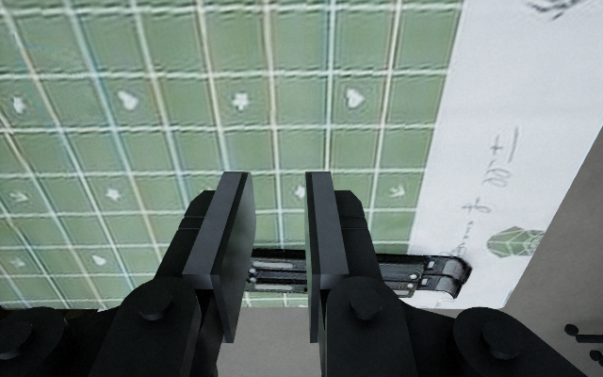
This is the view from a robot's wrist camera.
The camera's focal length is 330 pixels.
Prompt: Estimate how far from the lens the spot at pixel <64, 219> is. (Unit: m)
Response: 0.369m or so.

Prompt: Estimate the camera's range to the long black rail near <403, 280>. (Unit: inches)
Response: Its depth is about 16.0in.

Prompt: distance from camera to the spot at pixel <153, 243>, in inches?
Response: It's roughly 15.4in from the lens.

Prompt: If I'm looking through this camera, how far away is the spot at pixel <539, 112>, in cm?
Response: That's 30.0cm.

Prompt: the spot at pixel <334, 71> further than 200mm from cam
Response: yes

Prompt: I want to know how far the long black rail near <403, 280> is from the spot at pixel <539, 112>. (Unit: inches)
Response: The distance is about 8.9in.

